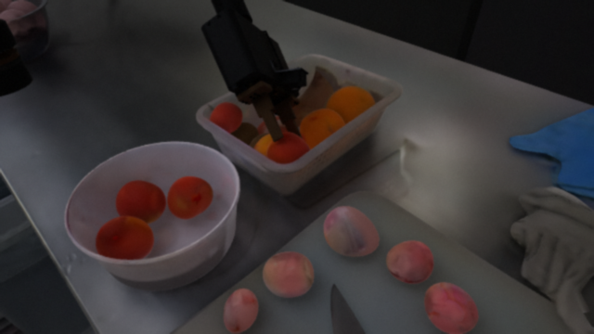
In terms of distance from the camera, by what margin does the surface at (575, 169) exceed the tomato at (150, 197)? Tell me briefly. Looks like 83 mm.
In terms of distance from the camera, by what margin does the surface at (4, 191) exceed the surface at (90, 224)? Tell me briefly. Looks like 705 mm.
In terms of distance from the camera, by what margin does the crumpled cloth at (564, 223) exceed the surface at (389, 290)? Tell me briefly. Looks like 58 mm.
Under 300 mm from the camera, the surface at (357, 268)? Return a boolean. False
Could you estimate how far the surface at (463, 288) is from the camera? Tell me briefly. Maybe 384 mm.
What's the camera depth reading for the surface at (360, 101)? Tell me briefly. Somewhere near 569 mm.
